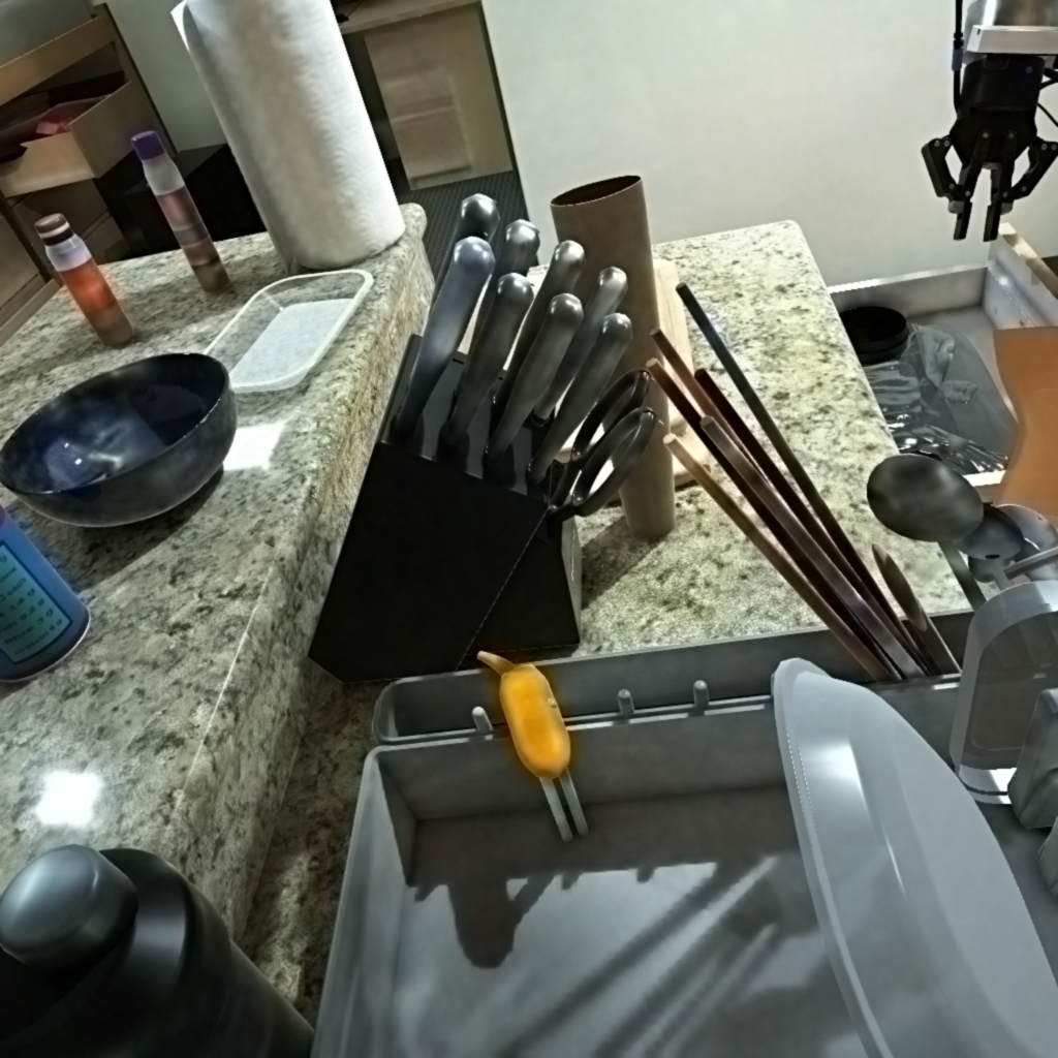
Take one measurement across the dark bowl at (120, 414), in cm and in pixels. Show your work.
True size ≈ 18.3 cm
Edges: (3, 485), (237, 407)
Apparent size = sqrt((237 - 3)^2 + (485 - 407)^2) = 247 px
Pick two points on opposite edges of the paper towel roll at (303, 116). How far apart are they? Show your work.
True size ≈ 15.0 cm
Edges: (231, 149), (360, 92)
Apparent size = sqrt((360 - 231)^2 + (149 - 92)^2) = 141 px
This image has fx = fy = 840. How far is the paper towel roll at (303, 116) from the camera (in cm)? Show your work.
Depth = focal length * true size / apparent size = 840 * 15.0 / 141 = 89.4 cm
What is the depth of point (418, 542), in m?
0.54
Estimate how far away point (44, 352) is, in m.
0.97
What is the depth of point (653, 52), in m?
1.97
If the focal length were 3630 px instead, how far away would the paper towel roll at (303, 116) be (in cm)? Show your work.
Depth = focal length * true size / apparent size = 3630 * 15.0 / 141 = 386.2 cm
